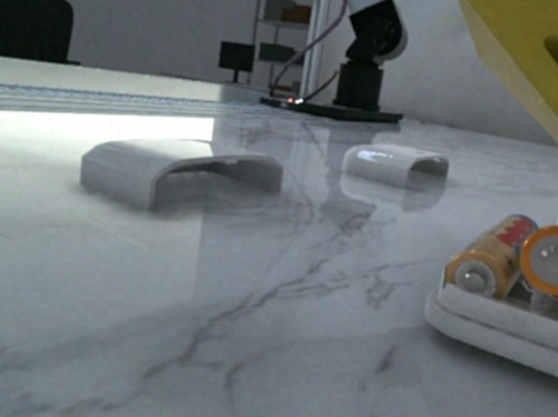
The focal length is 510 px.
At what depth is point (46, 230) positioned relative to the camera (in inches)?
4.41

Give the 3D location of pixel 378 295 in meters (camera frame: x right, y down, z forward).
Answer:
(0.020, 0.017, 0.099)

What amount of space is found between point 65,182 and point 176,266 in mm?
66

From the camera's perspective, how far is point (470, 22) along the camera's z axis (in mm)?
87

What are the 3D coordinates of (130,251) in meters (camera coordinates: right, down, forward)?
(-0.029, 0.008, 0.106)

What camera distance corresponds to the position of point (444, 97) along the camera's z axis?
0.92 meters

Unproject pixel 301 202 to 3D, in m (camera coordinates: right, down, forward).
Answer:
(0.008, -0.002, 0.165)

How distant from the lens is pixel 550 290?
0.232 ft

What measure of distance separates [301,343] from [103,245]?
0.05 meters

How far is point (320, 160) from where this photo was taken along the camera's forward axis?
0.26 meters

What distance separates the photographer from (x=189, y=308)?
85 millimetres

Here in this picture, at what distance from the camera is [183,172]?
0.19 meters

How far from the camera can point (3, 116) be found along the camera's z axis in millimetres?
255

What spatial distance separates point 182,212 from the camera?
137mm
